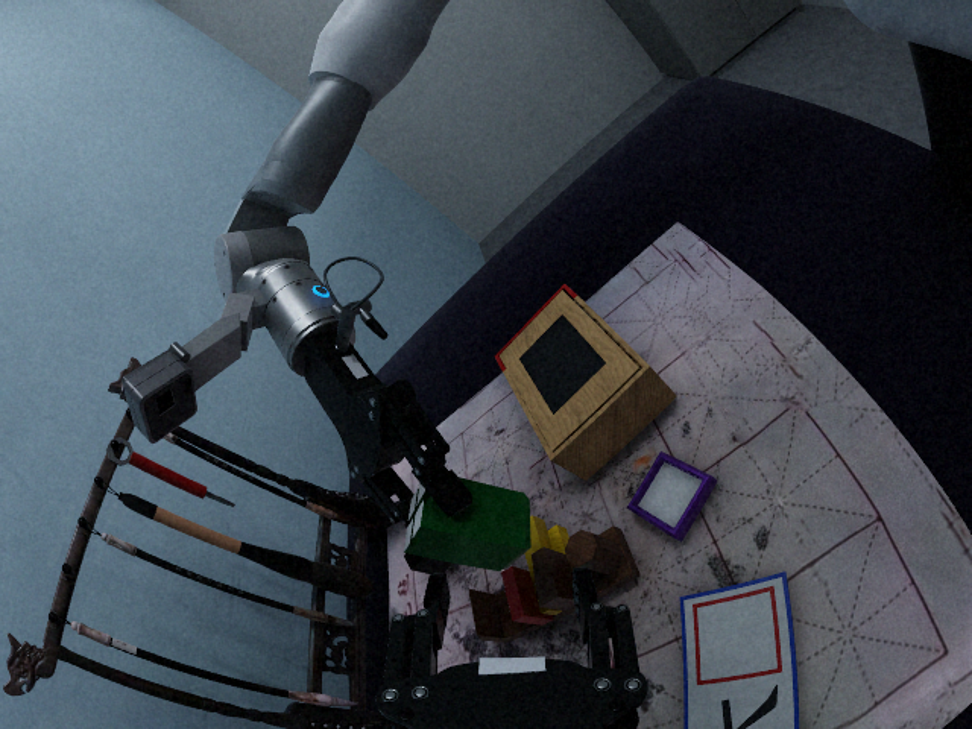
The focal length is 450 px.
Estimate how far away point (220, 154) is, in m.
1.026
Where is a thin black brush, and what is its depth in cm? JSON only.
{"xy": [304, 614], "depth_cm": 35.0}
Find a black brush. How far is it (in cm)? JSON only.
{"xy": [142, 653], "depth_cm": 21.5}
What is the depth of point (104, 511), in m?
0.357
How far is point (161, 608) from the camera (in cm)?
34.5
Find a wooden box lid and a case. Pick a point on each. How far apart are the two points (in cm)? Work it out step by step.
Wooden box lid: pixel (577, 375), depth ~ 36.1 cm
Case: pixel (623, 424), depth ~ 33.7 cm
Difference in the image plane ~ 5.0 cm
Depth difference = 36.1 - 33.7 = 2.4 cm
Distance = sqrt(difference in the image plane**2 + depth difference**2) = sqrt(5.0**2 + 2.4**2) = 5.5 cm
